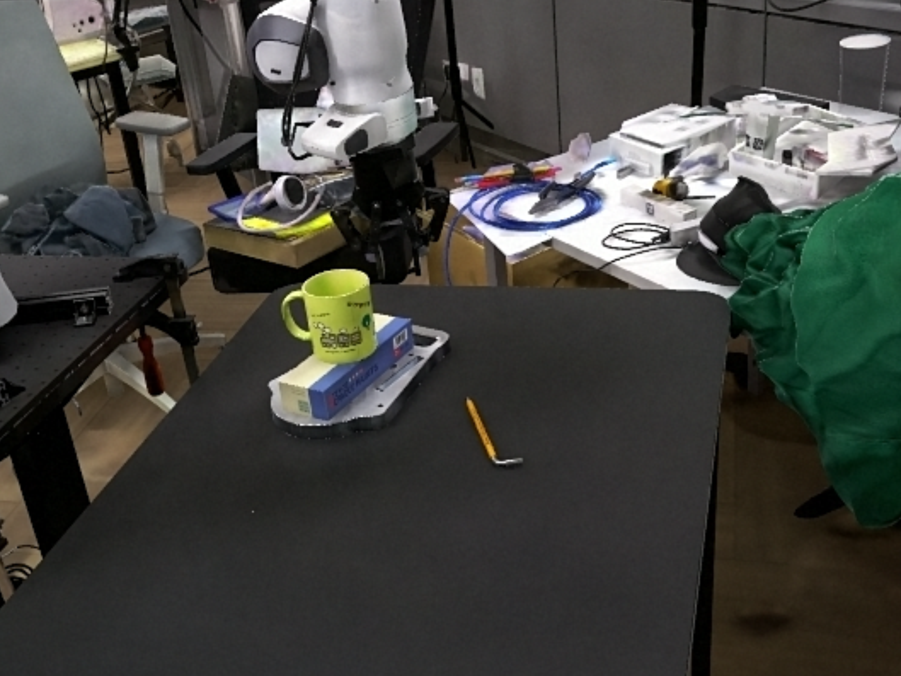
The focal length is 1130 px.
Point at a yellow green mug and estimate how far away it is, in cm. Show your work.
Position in the image: (331, 319)
Opposite edges: (322, 272), (334, 364)
Apparent size = √((334 - 322)² + (364 - 272)²) = 93 px
Actual size ≈ 12.3 cm
Distance from the camera = focal length · actual size / apparent size = 1130 · 12.3 / 93 = 149.5 cm
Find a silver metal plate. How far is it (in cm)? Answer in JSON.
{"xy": [380, 407], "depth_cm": 142.3}
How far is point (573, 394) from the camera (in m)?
1.42
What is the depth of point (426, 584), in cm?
114.5
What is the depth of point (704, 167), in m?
2.04
